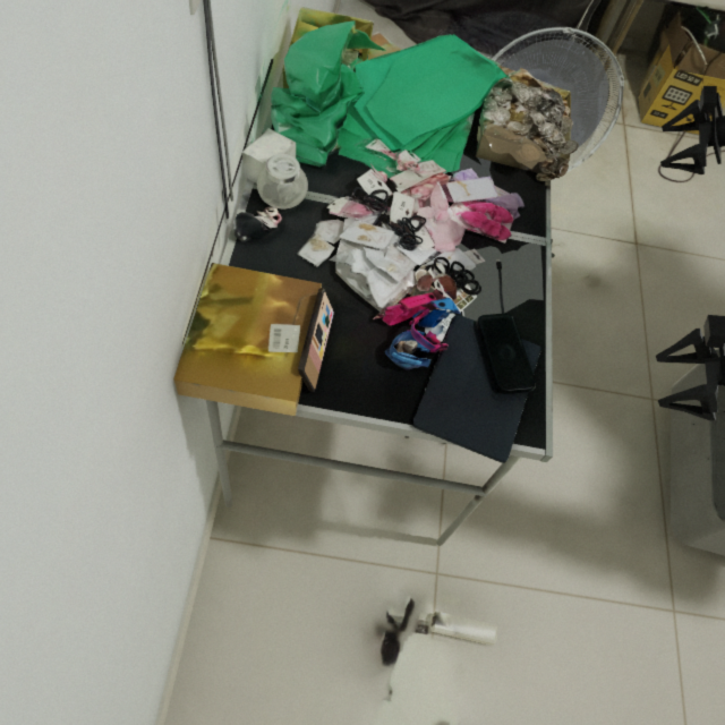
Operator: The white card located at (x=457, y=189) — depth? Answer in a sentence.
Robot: It's 1261 millimetres away.
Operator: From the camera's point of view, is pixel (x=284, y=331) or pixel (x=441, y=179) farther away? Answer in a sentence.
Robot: My answer is pixel (x=441, y=179).
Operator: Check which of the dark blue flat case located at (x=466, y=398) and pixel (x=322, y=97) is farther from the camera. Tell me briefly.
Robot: pixel (x=322, y=97)
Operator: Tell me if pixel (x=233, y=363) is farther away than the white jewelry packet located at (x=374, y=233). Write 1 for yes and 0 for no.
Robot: 0
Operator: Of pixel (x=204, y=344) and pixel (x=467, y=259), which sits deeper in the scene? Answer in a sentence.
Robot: The farther one is pixel (x=467, y=259).
